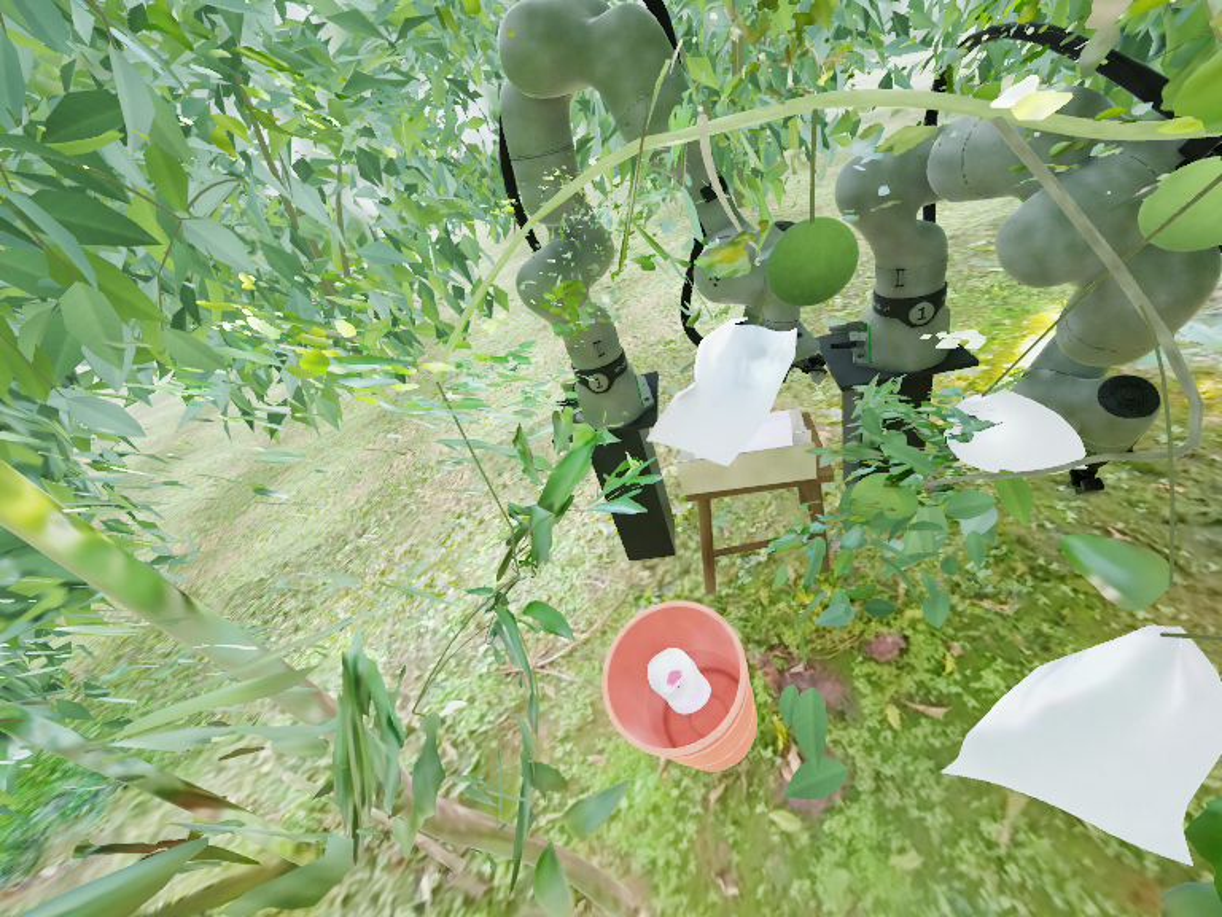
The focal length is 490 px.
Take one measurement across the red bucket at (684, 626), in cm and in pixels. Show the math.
Real span ≈ 27.0 cm
Edges: (604, 703), (747, 675)
Span in pixels = √((747 - 604)² + (703 - 675)²) = 146 px
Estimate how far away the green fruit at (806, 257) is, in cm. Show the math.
Real span ≈ 6.5 cm
Edges: (782, 233), (840, 291)
Span in pixels = √((840 - 782)² + (291 - 233)²) = 82 px
Distance from the camera = focal length × real span / span in pixels = 490 × 6.5 / 82 = 38.8 cm
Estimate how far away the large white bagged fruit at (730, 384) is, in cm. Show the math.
Real span ≈ 13.4 cm
Edges: (692, 453), (763, 327)
Span in pixels = √((763 - 692)² + (453 - 327)²) = 145 px
Distance from the camera = focal length × real span / span in pixels = 490 × 13.4 / 145 = 45.3 cm
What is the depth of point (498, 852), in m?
0.77
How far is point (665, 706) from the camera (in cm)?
111.4
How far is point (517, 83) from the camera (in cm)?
66.6
